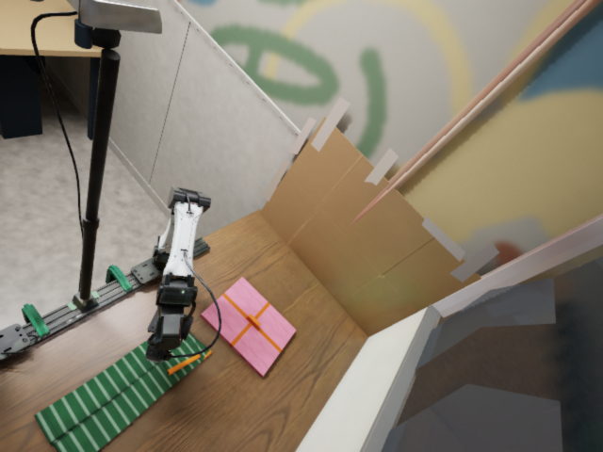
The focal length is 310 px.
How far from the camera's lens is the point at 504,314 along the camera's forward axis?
0.843 metres

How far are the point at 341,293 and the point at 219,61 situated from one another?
1.170 metres

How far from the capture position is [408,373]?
0.934 m

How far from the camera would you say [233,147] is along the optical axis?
151.4cm

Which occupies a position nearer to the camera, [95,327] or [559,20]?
[559,20]

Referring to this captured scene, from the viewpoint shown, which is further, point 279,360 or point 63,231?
point 63,231

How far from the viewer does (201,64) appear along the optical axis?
56.34 inches

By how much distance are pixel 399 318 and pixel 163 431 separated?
926 millimetres

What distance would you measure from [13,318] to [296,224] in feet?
4.484

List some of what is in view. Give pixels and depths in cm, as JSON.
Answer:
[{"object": "lid", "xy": [250, 314], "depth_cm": 115.8}]

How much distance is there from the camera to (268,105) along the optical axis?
1.301m

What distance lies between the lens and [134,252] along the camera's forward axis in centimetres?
187.8

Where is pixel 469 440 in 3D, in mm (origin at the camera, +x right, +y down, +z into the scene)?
(315, 402, 583)

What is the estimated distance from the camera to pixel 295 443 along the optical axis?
1026 millimetres

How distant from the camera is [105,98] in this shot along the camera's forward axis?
0.430m

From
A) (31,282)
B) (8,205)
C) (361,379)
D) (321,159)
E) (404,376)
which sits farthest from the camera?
(8,205)

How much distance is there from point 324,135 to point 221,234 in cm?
60.6

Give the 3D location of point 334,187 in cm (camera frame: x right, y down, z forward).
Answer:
(13.4, -15.3, 124.3)
